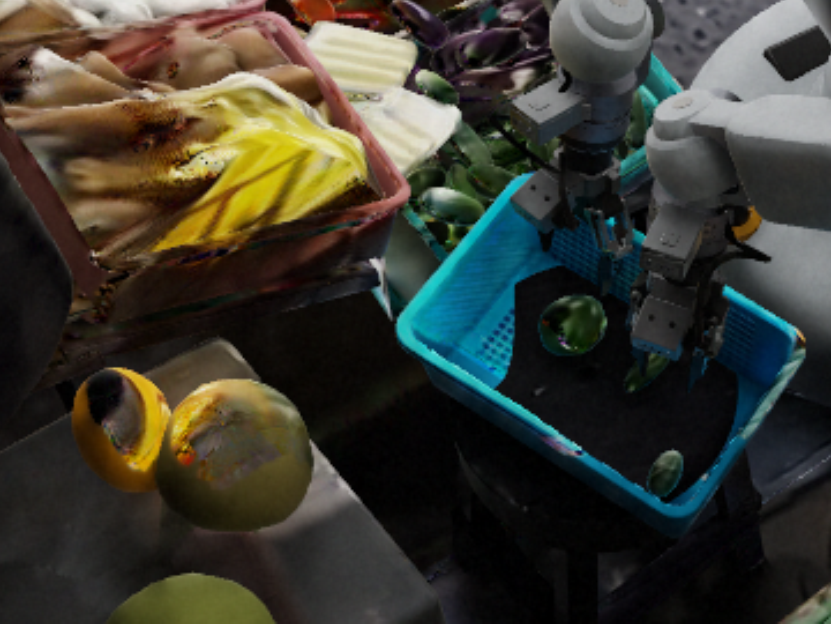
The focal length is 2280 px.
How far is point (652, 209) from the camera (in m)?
2.051
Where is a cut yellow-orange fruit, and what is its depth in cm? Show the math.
Location: (116, 419)
Endpoints: (108, 482), (129, 369)
Size in pixels = sqrt((129 - 108)**2 + (482 - 369)**2) = 115 px
True size ~ 10.1 cm
Distance from the camera = focal length * true size / size in pixels = 2280 * 10.1 / 115 = 200.2 cm
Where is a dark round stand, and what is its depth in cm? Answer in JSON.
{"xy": [508, 484], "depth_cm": 230.5}
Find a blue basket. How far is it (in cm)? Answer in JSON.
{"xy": [442, 317], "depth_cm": 232.9}
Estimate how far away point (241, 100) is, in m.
2.208
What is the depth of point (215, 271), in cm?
220.9
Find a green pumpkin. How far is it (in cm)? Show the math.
Location: (255, 435)
Endpoints: (159, 455), (313, 455)
Size in pixels = 313 - 159 = 154 px
True size ~ 13.1 cm
Distance from the camera = focal length * true size / size in pixels = 2280 * 13.1 / 154 = 193.9 cm
